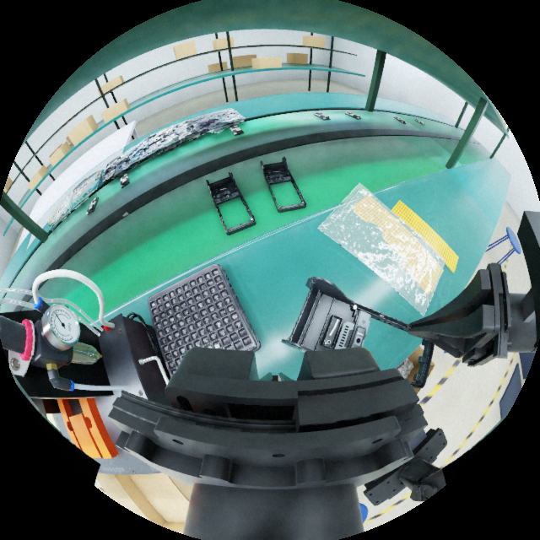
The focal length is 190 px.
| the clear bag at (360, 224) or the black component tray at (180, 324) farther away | clear bag |
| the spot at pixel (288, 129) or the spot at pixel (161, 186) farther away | spot at pixel (288, 129) |
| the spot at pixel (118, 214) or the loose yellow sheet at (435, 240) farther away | spot at pixel (118, 214) |
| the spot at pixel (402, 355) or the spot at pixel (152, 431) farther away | spot at pixel (402, 355) |
